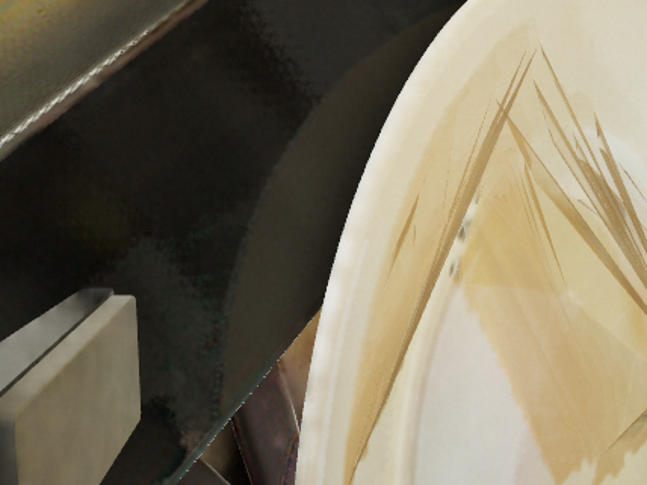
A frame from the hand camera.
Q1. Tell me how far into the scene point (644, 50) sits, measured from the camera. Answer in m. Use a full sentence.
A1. From the lens, point (644, 50) is about 0.288 metres away.

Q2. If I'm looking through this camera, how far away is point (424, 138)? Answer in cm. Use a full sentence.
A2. Measured from the camera, point (424, 138) is 19.7 centimetres away.

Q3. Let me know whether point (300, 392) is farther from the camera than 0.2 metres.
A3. Yes.

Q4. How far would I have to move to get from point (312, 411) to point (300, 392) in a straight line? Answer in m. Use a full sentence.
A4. A straight line from point (312, 411) to point (300, 392) would be 0.207 metres long.

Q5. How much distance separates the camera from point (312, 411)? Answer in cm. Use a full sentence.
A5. Point (312, 411) is at a depth of 16.7 centimetres.

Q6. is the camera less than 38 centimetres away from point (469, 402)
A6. Yes.

